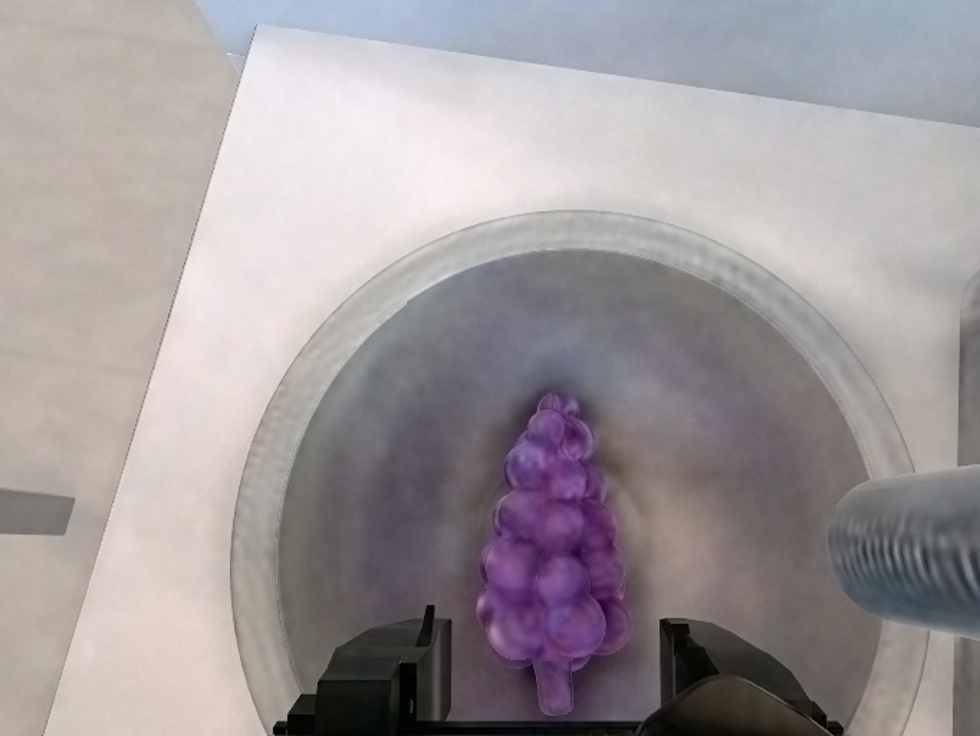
Q1. Please tell me how long the purple grapes seen at x=556, y=493 is. Round it.
A1. ~8 centimetres.

Q2. Check whether the purple grapes seen at x=556, y=493 measures more than 2 centimetres from side to side. Answer yes or no.
A2. Yes.

Q3. Depth reading at the purple grapes seen at x=556, y=493? Round it.
A3. ~23 centimetres.

